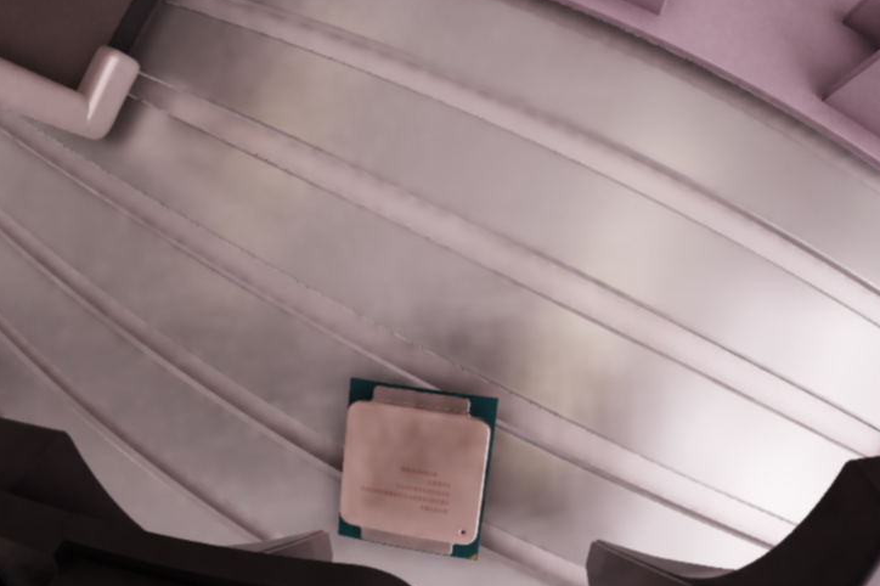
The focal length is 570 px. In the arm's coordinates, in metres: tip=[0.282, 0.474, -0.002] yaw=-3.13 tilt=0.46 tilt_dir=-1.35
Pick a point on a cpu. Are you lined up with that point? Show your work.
Cpu: at (409, 445)
Where the gripper would land: (464, 536)
Error right in the image: about -0.017 m
Error up in the image: about 0.028 m
Image right, in the arm's axes = (cos(yaw), sin(yaw)) = (cos(-3.13), sin(-3.13)) = (-1.000, -0.012)
Image up, in the arm's axes = (-sin(yaw), cos(yaw)) = (0.012, -1.000)
Move = error right * image right + error up * image up = -0.017 * (-1.000, -0.012) + 0.028 * (0.012, -1.000) = (0.017, -0.028) m
New position = tip + move = (0.282, 0.474) + (0.017, -0.028) = (0.299, 0.446) m
Length of the move = sqrt(0.017^2 + (-0.028)^2) = 0.033 m
Lined up (within 0.02 m)? 0.033 >= 0.02, so no
